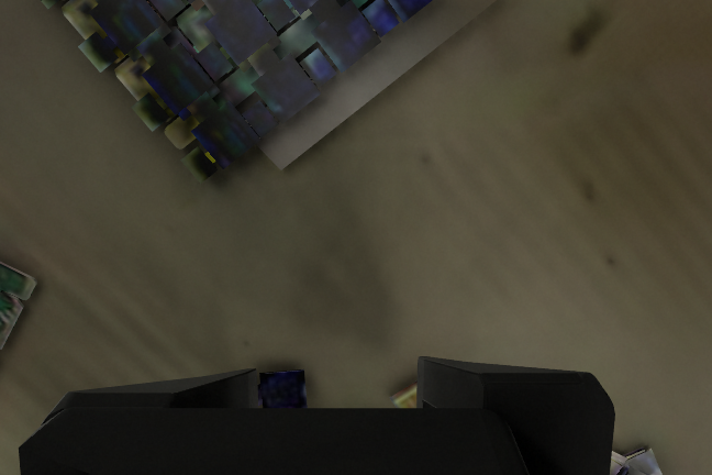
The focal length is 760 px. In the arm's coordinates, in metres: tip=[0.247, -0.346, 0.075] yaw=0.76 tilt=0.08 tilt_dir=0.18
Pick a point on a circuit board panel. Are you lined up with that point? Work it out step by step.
Circuit board panel: at (242, 24)
Where the gripper would land: (334, 357)
Error right in the image ≈ -0.021 m
Error up in the image ≈ 0.089 m
Image right, in the arm's axes = (cos(yaw), sin(yaw)) = (cos(0.76), sin(0.76)) = (0.725, 0.689)
Image up, in the arm's axes = (-sin(yaw), cos(yaw)) = (-0.689, 0.725)
Move = error right × image right + error up × image up = -0.021 × (0.725, 0.689) + 0.089 × (-0.689, 0.725) = (-0.077, 0.050) m
New position = tip + move = (0.247, -0.346) + (-0.077, 0.050) = (0.170, -0.296) m
Length of the move = √((-0.077)² + 0.050²) = 0.092 m
Lined up (within 0.02 m)? 0.092 ≥ 0.02, so no
